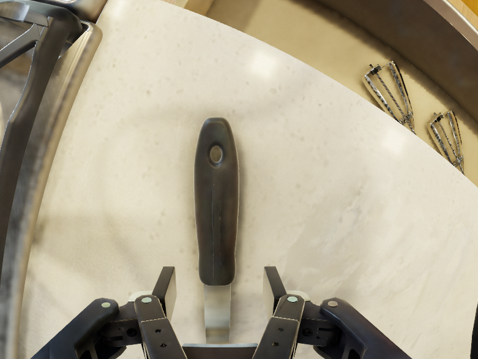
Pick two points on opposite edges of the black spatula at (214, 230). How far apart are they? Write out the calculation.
Actual size ≈ 2.9 cm
Edge pixels: (196, 230), (237, 230)
Size in pixels = 237 - 196 = 41 px
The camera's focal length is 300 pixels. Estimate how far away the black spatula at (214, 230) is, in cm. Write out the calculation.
Depth = focal length · actual size / size in pixels = 300 · 2.9 / 41 = 21.2 cm
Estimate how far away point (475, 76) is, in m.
0.280
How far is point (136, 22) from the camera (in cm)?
19.0
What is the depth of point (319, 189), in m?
0.219
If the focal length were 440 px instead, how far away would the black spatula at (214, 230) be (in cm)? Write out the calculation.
Depth = focal length · actual size / size in pixels = 440 · 2.9 / 41 = 31.1 cm
